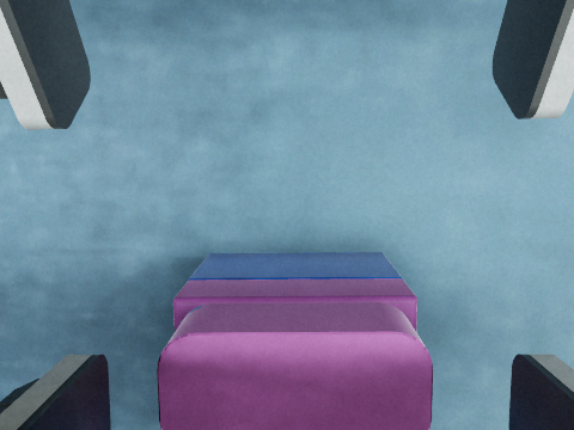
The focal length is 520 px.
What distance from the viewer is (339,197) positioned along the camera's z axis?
0.603ft

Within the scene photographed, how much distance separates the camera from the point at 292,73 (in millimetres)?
179

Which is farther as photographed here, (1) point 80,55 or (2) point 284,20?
(2) point 284,20

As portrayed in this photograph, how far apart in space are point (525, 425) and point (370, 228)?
0.09 m

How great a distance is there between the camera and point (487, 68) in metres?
0.18

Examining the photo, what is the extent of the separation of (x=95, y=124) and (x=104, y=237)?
0.04 meters

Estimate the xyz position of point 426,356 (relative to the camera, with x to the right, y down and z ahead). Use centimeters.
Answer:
(3.0, 3.0, 11.1)

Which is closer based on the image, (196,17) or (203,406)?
(203,406)

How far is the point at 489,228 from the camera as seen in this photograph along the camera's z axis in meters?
0.18

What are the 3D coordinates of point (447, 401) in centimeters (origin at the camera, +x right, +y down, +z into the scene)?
(6.0, 7.0, 19.3)

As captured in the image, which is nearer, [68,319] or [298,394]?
[298,394]

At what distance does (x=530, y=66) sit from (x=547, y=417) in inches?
2.50

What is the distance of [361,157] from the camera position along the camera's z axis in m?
0.18

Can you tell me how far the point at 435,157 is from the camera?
18.1 cm

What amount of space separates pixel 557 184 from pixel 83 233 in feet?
0.56

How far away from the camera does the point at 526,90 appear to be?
0.09m

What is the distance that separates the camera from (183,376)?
0.11 meters

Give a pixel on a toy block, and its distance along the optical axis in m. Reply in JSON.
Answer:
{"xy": [337, 266], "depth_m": 0.164}
